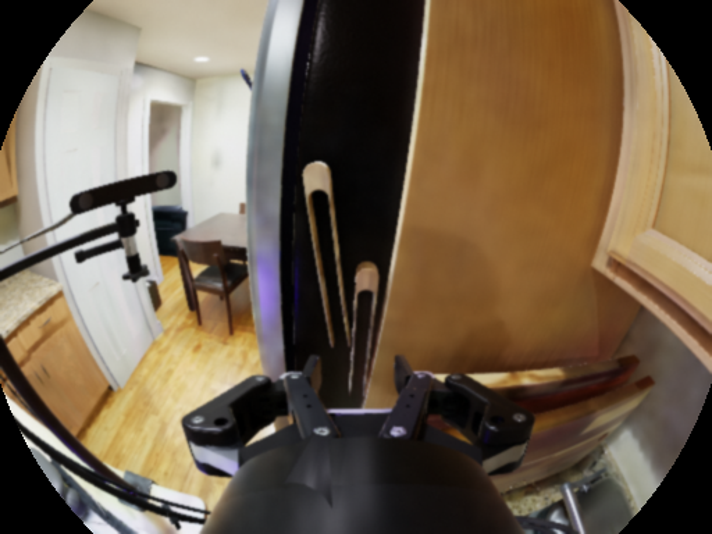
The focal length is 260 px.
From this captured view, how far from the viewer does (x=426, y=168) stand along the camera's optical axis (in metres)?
0.227

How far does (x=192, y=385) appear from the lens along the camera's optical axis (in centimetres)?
138.2

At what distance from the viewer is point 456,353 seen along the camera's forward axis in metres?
0.330

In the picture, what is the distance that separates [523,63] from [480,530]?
0.335 m

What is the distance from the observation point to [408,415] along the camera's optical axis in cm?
8.3

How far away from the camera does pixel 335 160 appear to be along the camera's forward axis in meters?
0.241

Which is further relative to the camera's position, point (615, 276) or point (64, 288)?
point (64, 288)

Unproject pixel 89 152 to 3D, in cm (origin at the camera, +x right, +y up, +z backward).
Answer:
(-149.5, 64.4, -77.9)

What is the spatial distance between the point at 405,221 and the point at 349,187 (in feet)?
0.217

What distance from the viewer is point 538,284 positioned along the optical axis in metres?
0.284

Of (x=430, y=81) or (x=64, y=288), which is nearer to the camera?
(x=430, y=81)

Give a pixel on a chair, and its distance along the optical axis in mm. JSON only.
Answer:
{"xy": [209, 255], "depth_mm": 1600}

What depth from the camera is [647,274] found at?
0.506 ft

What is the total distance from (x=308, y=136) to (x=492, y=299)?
285 mm

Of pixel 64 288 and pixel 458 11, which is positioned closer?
pixel 458 11

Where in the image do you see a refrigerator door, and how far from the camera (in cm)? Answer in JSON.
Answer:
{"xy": [269, 181], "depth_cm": 25.1}

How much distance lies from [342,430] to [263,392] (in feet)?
0.174

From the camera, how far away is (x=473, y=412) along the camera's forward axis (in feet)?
0.317

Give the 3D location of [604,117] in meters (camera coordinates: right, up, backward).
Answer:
(0.323, 0.195, -0.181)
